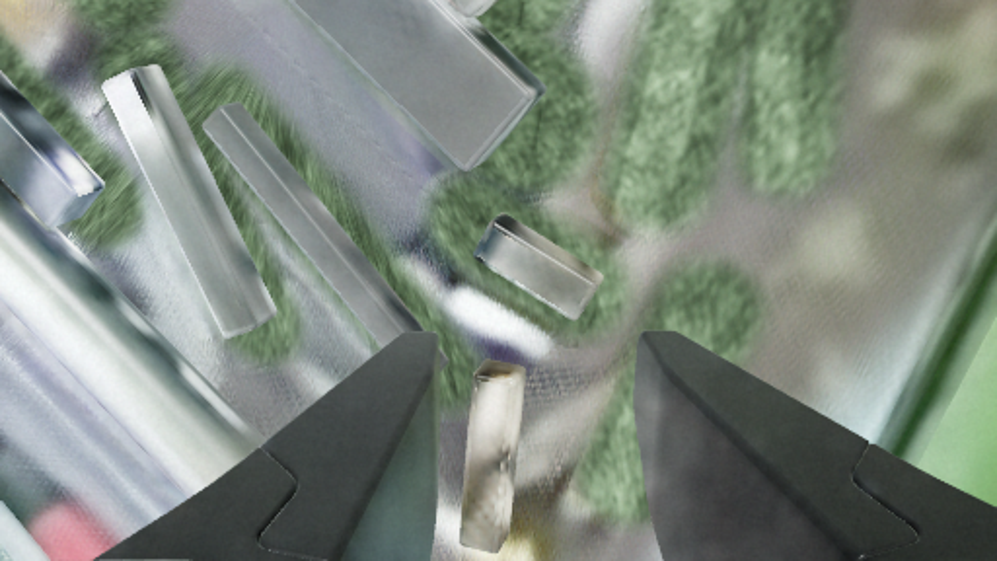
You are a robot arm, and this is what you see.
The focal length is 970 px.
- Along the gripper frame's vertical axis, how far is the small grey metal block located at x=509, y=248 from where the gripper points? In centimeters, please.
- 1.2 centimeters down.
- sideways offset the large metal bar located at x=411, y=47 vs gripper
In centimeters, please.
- 1.7 centimeters to the left.
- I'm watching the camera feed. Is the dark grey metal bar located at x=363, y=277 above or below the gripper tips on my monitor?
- Above.
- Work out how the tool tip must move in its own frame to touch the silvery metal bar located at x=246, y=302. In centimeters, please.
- 5.3 centimeters to the left, 2.9 centimeters down, 8.2 centimeters forward.
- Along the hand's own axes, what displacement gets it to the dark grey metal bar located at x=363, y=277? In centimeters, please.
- 2.9 centimeters to the left, 2.1 centimeters down, 7.7 centimeters forward.
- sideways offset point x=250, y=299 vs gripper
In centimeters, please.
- 5.3 centimeters to the left.
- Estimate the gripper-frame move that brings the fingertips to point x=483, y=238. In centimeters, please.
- 0.5 centimeters to the left, 1.1 centimeters down, 7.0 centimeters forward.
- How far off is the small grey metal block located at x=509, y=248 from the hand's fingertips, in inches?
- 2.7 inches.
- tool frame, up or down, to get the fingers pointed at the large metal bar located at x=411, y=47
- Up.
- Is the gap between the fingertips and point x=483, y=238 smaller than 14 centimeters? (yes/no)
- Yes.
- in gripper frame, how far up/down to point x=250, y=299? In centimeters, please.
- 2.9 centimeters down.
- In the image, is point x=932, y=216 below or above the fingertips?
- Above.
